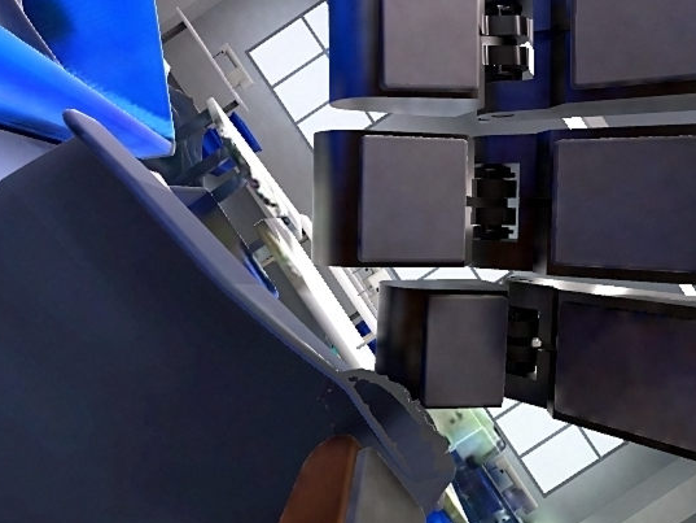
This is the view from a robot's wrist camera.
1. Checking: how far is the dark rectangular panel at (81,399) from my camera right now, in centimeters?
13.8
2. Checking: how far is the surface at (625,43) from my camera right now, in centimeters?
9.6
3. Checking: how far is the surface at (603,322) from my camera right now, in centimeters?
11.8
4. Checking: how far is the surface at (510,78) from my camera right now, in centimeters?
11.2
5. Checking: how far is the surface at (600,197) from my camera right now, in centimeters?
10.5
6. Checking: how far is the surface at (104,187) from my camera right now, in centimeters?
14.9
